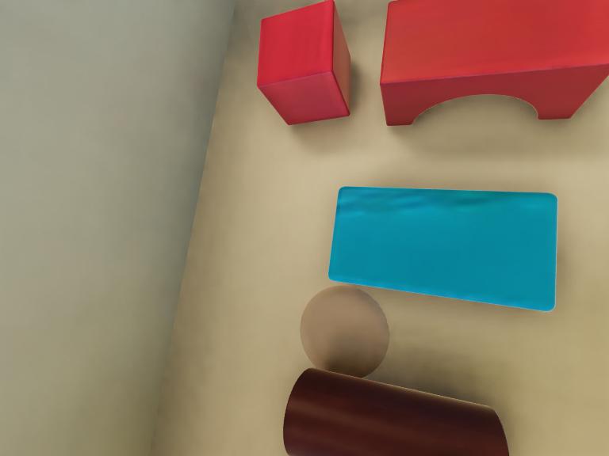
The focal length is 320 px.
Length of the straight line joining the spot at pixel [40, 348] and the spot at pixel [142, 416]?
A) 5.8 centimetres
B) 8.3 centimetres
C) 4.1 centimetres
A

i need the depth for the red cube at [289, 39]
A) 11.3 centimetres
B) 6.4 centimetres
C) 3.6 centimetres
A

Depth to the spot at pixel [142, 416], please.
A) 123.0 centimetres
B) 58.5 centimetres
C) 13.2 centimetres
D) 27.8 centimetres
C

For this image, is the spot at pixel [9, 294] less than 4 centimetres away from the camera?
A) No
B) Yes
A

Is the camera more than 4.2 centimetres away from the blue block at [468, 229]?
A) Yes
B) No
A

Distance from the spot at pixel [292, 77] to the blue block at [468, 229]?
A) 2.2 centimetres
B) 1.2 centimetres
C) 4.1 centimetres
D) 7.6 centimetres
D

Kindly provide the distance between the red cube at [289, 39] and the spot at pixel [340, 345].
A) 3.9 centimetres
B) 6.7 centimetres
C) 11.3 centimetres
C

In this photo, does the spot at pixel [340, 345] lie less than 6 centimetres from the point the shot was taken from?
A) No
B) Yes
A

